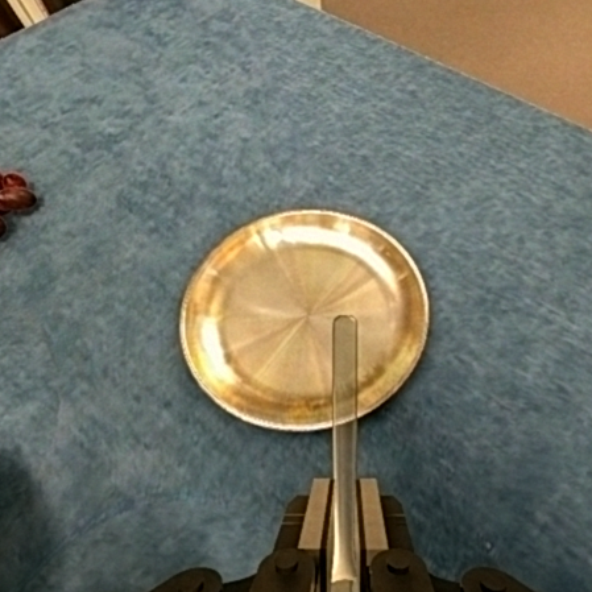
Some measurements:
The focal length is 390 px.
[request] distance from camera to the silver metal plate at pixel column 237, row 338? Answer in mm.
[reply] 234 mm
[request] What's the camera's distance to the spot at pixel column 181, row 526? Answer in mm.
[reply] 189 mm
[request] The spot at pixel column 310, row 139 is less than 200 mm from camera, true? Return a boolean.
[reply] false
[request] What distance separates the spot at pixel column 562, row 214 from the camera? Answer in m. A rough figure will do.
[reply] 0.25 m
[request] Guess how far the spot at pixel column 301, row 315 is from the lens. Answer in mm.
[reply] 237 mm
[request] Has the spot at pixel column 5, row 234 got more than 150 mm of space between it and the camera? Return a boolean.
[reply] true
